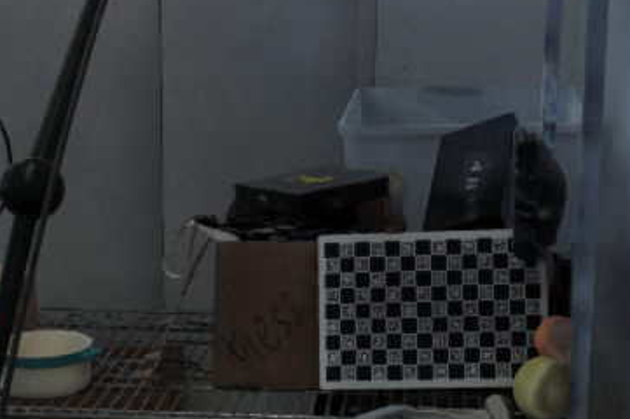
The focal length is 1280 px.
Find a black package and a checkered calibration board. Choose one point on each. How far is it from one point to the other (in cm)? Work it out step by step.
Black package: at (301, 189), depth ≈ 178.6 cm
Checkered calibration board: at (372, 334), depth ≈ 168.0 cm
Offset across the image ≈ 21.8 cm
Depth offset = 178.6 − 168.0 = 10.6 cm
Distance = √(offset across the image² + depth offset²) = √(21.8² + 10.6²) = 24.2 cm
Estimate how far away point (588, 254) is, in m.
1.562
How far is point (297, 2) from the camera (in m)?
2.658
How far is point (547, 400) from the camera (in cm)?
158.5
